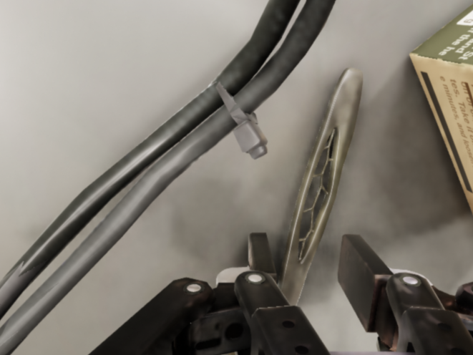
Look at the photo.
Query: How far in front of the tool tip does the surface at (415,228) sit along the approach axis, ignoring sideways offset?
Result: 21 mm.
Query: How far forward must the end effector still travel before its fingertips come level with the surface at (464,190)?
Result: 22 mm.
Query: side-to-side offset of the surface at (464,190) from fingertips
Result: Right 73 mm.
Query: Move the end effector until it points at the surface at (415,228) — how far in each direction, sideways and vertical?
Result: Right 54 mm; up 3 mm.
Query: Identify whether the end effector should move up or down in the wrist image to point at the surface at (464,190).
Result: Up.
